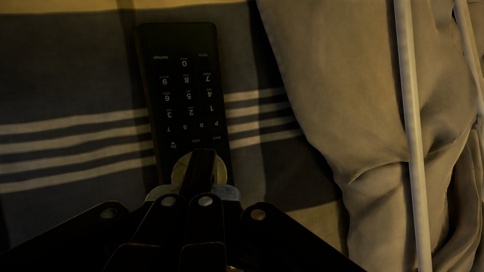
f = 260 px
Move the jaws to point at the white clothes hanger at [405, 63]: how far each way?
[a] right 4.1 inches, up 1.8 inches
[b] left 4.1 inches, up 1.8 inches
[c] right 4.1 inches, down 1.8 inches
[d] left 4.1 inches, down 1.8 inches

a

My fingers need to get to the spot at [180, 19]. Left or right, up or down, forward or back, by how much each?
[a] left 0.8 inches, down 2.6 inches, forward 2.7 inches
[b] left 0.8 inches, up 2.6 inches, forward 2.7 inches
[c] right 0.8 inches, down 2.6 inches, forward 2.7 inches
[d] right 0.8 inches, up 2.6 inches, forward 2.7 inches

b

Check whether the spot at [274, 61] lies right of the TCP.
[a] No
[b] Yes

b

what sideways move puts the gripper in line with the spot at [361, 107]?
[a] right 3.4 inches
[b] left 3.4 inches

a

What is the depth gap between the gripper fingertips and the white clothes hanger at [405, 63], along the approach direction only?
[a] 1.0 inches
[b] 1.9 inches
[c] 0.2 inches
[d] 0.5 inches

a

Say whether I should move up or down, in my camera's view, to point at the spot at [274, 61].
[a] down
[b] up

b

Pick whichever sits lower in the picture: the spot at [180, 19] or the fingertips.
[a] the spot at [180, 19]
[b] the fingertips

b

